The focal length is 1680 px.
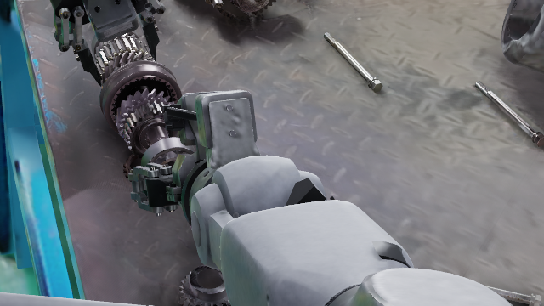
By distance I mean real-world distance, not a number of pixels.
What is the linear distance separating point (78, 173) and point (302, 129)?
229 millimetres

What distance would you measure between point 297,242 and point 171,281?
17.35 inches

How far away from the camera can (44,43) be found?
1754 mm

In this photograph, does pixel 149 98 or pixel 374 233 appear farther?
pixel 149 98

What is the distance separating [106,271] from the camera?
1514 millimetres

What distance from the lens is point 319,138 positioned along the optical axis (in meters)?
1.667

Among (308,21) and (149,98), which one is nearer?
(149,98)

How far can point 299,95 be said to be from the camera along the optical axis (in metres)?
1.715

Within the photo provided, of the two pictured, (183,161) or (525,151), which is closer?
(183,161)

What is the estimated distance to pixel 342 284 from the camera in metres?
1.018

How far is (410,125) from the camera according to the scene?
1.690m

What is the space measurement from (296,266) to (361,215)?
0.102 metres

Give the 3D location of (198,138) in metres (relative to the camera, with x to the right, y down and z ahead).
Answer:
(-0.061, -0.012, 1.390)

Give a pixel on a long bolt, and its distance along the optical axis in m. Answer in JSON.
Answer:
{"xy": [498, 102], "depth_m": 1.712}

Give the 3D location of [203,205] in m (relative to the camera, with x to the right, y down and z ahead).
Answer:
(-0.050, 0.038, 1.225)

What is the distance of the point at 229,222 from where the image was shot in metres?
1.156

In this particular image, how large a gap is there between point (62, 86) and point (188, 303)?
1.105 feet

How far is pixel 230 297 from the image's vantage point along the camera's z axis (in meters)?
1.155
